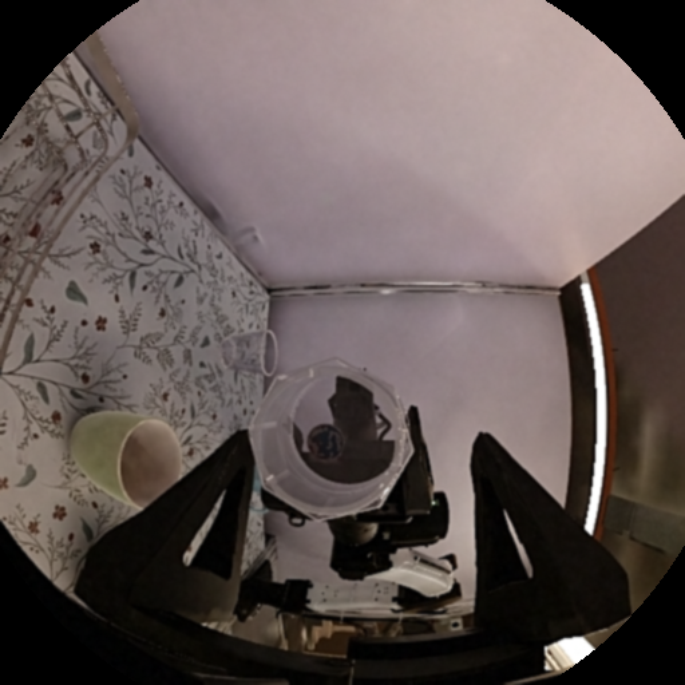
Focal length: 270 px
1. Am I, at my fingertips, closer than 7 inches to the point at (377, 147)?
no
2. Is 4.8 inches more than the distance from the fingertips to the silver wire dish rack at pixel (131, 114)?
no
3. is the gripper right of the point at (46, 249)
yes
4. How far ahead of the fingertips is the point at (46, 249), measured along the gripper's pointing direction in inches?
Still 0.9 inches.
5. Where's the point at (58, 252) relative to the claw, left or right?
Left, no doubt.
